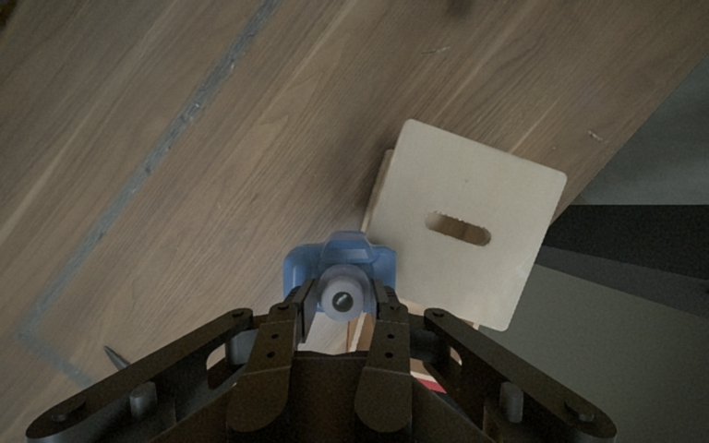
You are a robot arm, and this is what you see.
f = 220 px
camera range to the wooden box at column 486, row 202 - 191 millimeters
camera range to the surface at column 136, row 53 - 286 millimeters
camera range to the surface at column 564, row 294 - 1211 millimeters
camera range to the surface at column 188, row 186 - 299 millimeters
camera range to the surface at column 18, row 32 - 283 millimeters
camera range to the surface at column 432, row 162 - 188 millimeters
